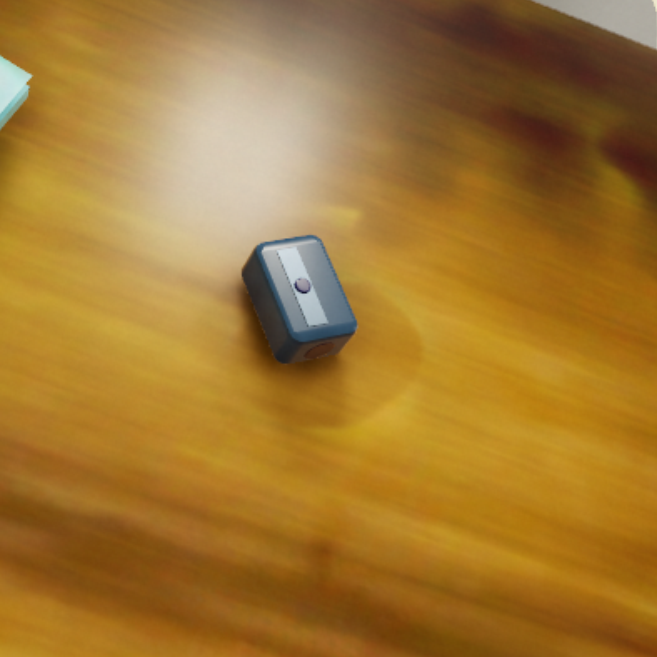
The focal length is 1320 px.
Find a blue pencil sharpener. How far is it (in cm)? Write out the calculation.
Position in the image: (295, 289)
Endpoints: (274, 240), (322, 356)
Apparent span = sqrt((322 - 274)**2 + (356 - 240)**2) = 126 px
Real span ~ 2.9 cm
Distance = focal length * real span / apparent span = 1320 * 2.9 / 126 = 30.4 cm
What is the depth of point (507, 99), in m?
0.353
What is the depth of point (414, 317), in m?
0.314
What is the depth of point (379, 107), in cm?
34.0
